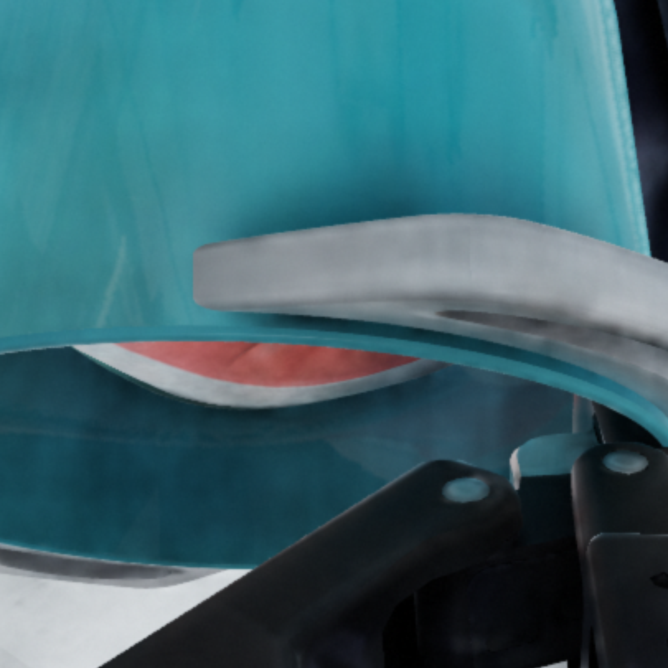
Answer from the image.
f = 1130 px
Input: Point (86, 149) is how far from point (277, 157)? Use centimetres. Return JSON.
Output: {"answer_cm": 1.9}
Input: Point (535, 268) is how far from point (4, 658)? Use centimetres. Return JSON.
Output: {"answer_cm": 24.7}
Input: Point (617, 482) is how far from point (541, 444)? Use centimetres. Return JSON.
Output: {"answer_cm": 2.1}
